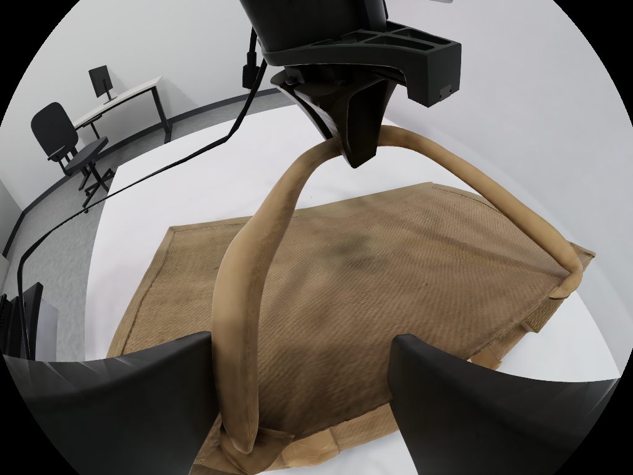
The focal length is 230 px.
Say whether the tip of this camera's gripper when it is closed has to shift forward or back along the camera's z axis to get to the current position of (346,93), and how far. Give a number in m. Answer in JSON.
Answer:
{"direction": "forward", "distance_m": 0.022}

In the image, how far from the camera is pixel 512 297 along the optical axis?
83 millimetres

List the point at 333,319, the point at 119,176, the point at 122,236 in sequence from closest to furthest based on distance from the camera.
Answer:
the point at 333,319 < the point at 122,236 < the point at 119,176

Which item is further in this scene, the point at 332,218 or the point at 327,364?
the point at 332,218

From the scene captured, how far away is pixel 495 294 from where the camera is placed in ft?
0.300

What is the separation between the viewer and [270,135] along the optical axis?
0.431 m

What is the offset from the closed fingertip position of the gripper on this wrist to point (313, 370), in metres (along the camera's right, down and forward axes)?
(0.002, 0.011, 0.013)

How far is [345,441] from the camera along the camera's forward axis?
124 mm

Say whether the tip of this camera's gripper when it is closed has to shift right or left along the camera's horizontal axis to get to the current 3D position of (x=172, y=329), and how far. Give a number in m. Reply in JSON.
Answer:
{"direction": "left", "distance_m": 0.089}

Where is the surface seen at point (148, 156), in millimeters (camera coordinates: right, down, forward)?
(-392, -189, 418)

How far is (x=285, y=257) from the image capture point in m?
0.205

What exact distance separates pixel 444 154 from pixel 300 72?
0.356 feet

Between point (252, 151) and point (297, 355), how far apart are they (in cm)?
38.1

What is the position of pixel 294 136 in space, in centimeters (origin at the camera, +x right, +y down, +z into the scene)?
(-4.3, -19.9, 42.3)

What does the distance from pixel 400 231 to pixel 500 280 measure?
121mm

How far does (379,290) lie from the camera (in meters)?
0.130

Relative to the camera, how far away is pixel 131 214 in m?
0.296

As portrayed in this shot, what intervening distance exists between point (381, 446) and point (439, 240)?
18.4 centimetres

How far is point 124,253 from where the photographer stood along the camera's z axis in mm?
246

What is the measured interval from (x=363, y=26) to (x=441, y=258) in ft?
0.516

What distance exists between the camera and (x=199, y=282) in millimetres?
172

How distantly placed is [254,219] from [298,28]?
0.079m

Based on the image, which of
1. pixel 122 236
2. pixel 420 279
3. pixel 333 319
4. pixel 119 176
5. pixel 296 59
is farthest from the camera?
pixel 119 176

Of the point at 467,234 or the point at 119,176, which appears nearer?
the point at 467,234

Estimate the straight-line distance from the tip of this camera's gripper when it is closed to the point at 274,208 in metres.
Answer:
0.059

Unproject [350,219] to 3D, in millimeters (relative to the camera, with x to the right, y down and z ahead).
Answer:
(39, -21, 263)

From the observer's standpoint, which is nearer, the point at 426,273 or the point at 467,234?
the point at 426,273
